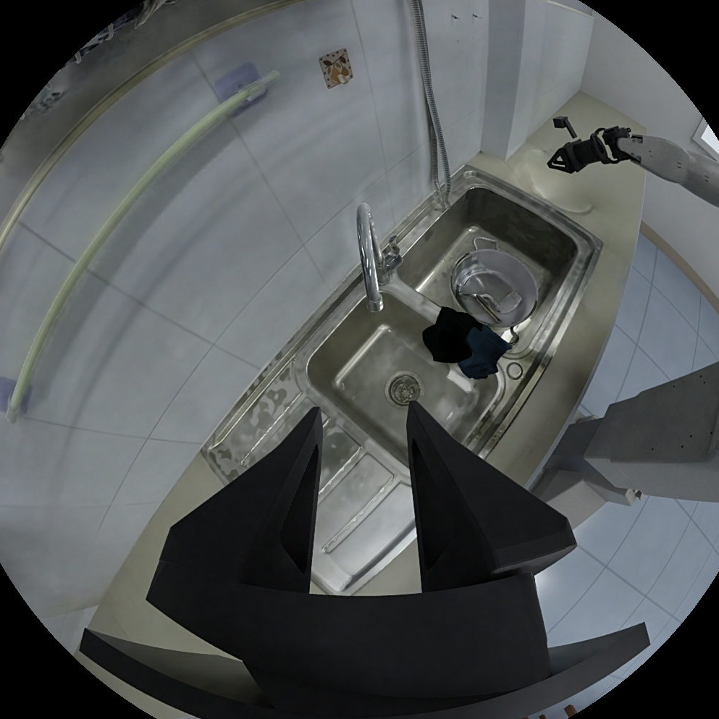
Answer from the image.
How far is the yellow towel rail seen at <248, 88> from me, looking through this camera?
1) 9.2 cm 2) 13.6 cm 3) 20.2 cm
3) 20.2 cm
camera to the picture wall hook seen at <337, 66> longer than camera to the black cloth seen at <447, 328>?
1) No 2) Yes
1) No
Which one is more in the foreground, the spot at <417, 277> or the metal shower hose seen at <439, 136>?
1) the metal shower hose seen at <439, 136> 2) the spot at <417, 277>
1) the metal shower hose seen at <439, 136>
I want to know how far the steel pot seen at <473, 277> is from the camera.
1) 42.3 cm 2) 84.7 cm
2) 84.7 cm
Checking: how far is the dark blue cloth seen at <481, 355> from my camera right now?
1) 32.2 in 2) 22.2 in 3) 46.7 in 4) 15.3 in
2) 22.2 in
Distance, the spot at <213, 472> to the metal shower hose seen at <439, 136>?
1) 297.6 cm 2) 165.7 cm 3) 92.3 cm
3) 92.3 cm
